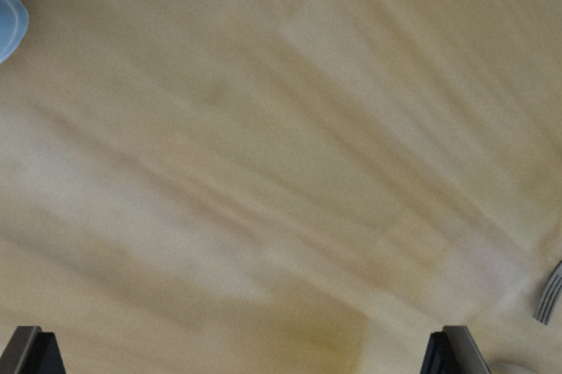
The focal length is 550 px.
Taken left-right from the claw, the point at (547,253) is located 216 millimeters to the right.
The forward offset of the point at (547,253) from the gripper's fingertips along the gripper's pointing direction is 214 millimeters.
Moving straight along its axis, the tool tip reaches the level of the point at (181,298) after 126 millimeters.
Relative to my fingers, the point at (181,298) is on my left.
